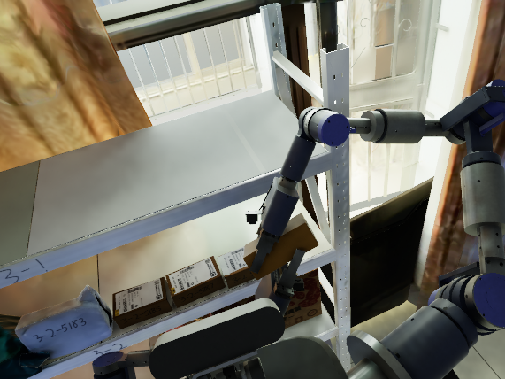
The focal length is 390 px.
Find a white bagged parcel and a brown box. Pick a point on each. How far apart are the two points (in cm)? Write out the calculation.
White bagged parcel: at (65, 319), depth ≈ 97.4 cm
Brown box: at (133, 308), depth ≈ 104.2 cm
Difference across the image ≈ 14.7 cm
Depth difference = 104.2 − 97.4 = 6.8 cm
Straight-line distance = √(difference across the image² + depth difference²) = √(14.7² + 6.8²) = 16.2 cm
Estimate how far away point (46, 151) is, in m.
1.130
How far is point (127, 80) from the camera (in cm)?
103.4
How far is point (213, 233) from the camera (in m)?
1.294
